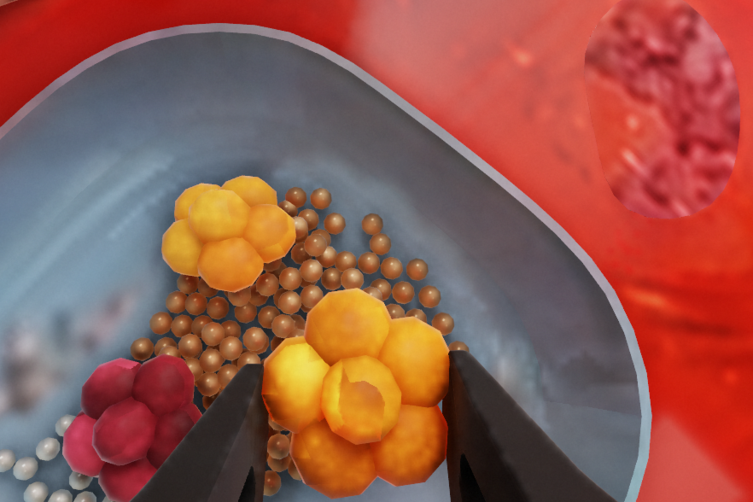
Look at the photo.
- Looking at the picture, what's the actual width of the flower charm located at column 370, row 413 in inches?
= 1.1
